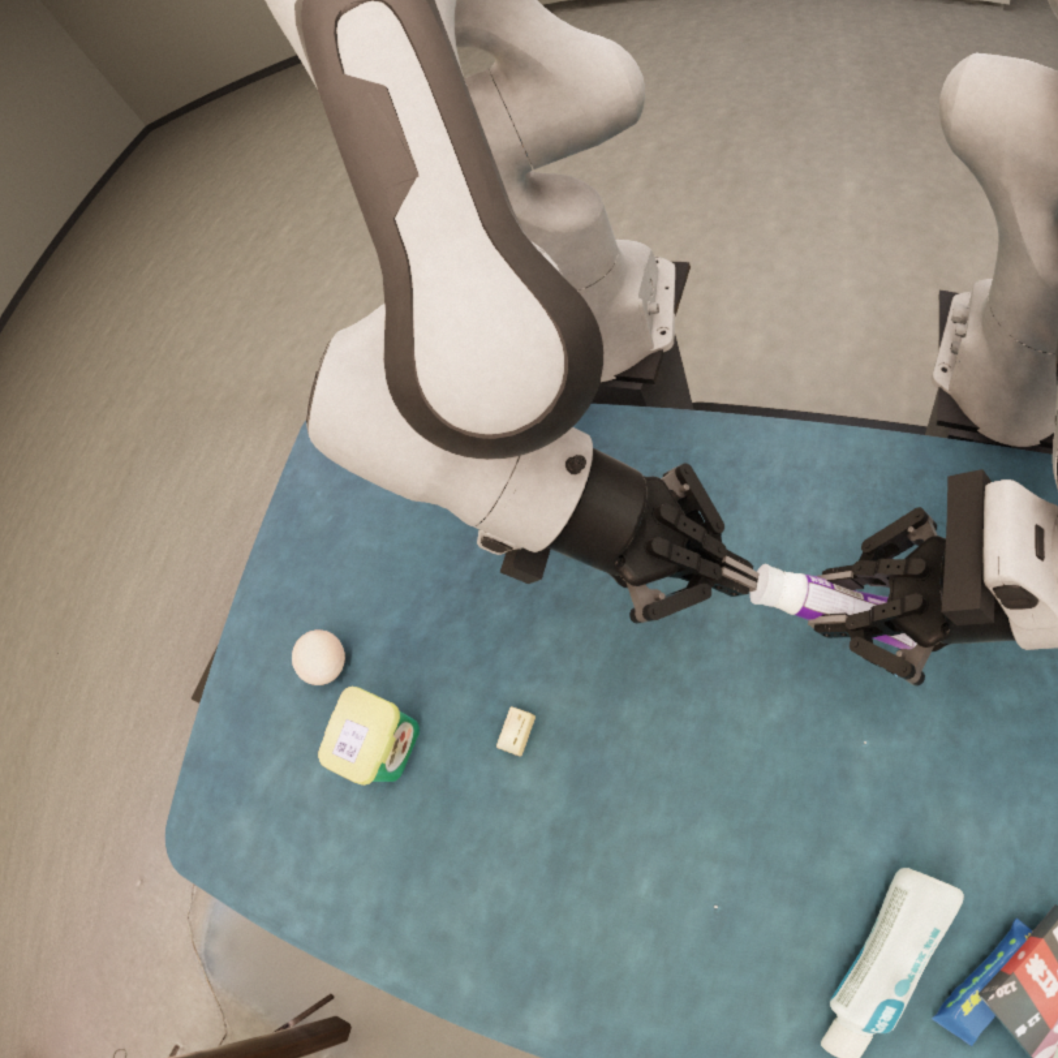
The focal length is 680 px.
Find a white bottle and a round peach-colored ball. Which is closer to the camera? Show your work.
White bottle: at (916, 911), depth ≈ 43.4 cm
Round peach-colored ball: at (322, 662), depth ≈ 70.7 cm
Compare the depths: 43.4 < 70.7
Closer to the camera: white bottle
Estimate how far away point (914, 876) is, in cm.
45.3
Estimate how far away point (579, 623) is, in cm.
68.8
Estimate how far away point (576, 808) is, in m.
0.615
